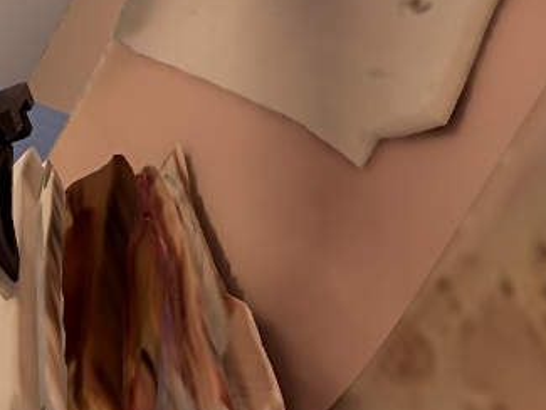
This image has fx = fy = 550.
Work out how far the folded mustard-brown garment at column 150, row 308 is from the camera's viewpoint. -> approx. 33 centimetres
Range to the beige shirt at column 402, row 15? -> approx. 32 centimetres
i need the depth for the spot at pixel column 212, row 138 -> approx. 44 centimetres
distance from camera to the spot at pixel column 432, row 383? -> approx. 26 centimetres
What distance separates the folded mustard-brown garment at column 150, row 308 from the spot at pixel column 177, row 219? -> approx. 8 centimetres
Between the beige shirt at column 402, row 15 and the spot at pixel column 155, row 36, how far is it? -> approx. 31 centimetres
